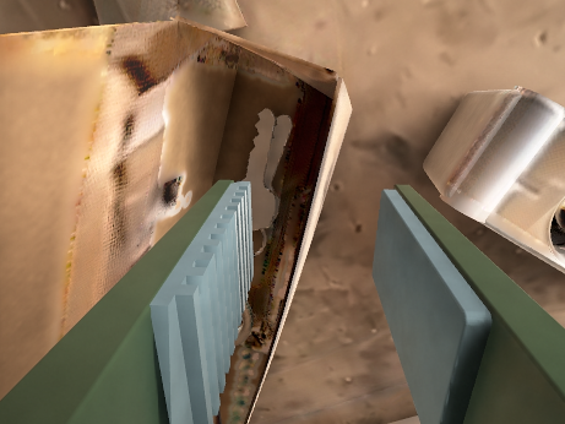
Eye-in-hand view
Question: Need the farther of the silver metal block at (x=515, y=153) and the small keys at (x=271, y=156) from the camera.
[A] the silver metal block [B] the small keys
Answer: [B] the small keys

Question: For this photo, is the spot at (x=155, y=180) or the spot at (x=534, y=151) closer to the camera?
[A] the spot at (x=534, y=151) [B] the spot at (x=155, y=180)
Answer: [A] the spot at (x=534, y=151)

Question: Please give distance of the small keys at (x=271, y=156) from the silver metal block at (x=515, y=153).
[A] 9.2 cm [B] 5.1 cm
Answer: [A] 9.2 cm

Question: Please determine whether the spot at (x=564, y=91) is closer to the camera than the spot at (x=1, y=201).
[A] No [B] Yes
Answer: [A] No

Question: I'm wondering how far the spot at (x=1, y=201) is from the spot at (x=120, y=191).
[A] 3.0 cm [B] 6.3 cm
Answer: [A] 3.0 cm

